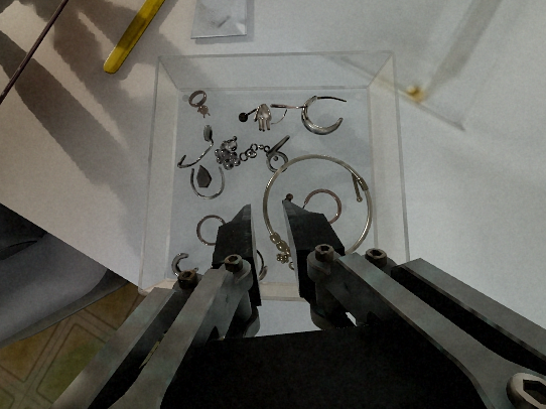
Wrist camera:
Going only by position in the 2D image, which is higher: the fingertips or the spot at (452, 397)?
The fingertips

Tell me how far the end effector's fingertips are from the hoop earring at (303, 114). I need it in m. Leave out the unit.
0.060

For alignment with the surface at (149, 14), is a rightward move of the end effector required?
No

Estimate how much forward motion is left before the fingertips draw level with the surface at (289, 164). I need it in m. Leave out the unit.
0.015

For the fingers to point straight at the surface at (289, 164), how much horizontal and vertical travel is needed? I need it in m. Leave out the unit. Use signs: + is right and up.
[0.014, 0.020]

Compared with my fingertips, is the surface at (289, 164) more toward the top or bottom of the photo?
Top

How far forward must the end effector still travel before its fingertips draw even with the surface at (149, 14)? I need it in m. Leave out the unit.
0.077

